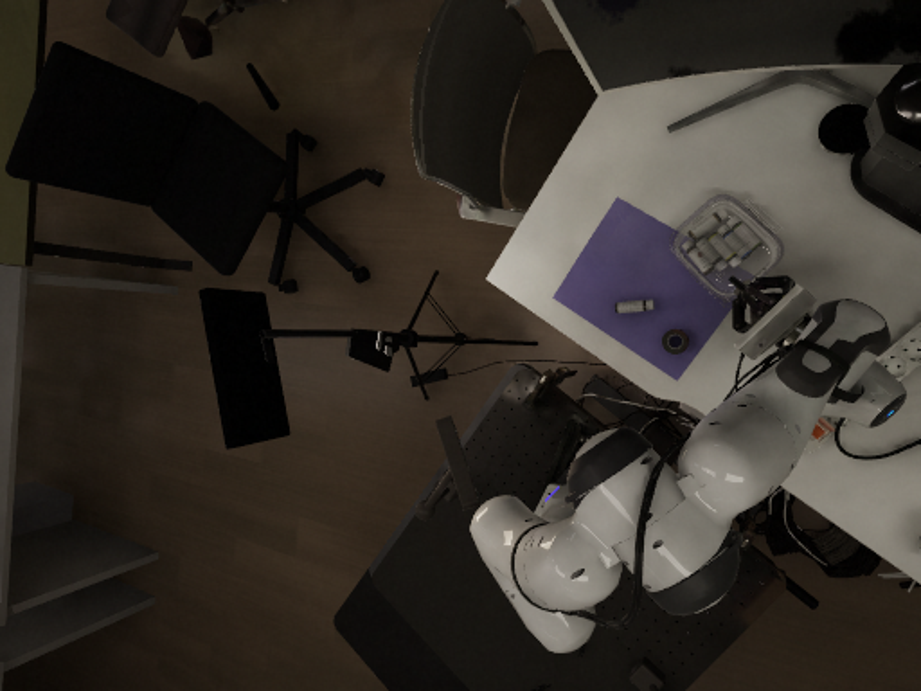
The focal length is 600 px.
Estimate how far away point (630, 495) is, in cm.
65.7
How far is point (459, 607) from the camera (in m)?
1.452
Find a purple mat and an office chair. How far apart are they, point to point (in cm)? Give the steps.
Purple mat: pixel (626, 265), depth ≈ 130.0 cm
Office chair: pixel (162, 170), depth ≈ 215.4 cm
Offset in the image plane ≈ 149.3 cm
Depth offset = 215.4 - 130.0 = 85.4 cm
Distance = √(offset in the image plane² + depth offset²) = √(149.3² + 85.4²) = 172.0 cm
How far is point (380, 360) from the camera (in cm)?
170.8
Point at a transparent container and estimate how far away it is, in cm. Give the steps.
Pixel: (718, 229)
Opposite edges: (694, 279), (763, 210)
Apparent span = √((763 - 694)² + (279 - 210)²) = 98 px
True span ≈ 17.8 cm
Distance from the camera = focal length · true span / apparent span = 600 · 17.8 / 98 = 109.0 cm
